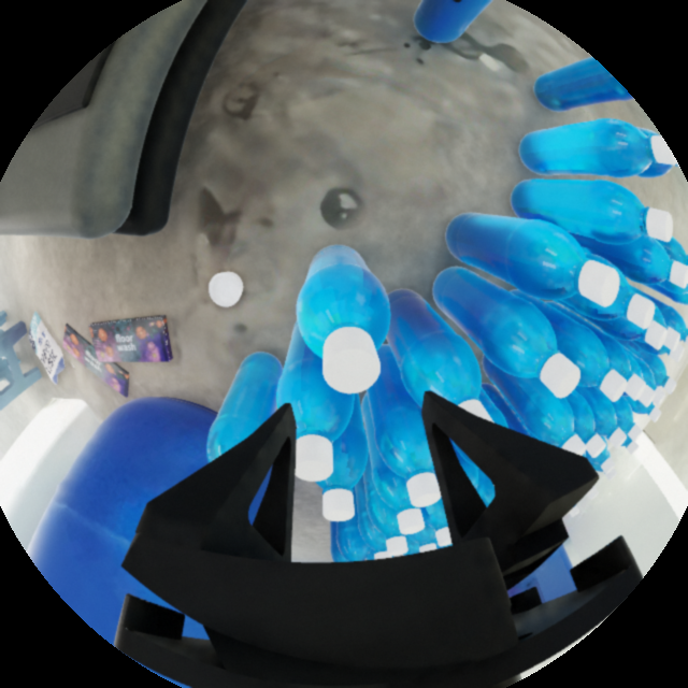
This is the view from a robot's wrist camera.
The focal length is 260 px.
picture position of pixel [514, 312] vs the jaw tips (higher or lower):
higher
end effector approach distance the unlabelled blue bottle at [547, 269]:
3.1 inches
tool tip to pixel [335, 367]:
1.1 inches
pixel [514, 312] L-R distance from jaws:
right by 6.1 inches
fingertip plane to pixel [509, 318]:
4.0 inches
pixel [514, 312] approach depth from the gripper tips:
4.1 inches
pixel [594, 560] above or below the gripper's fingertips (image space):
below
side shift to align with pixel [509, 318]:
right by 5.9 inches
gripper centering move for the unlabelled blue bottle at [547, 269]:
right by 6.4 inches / up by 2.2 inches
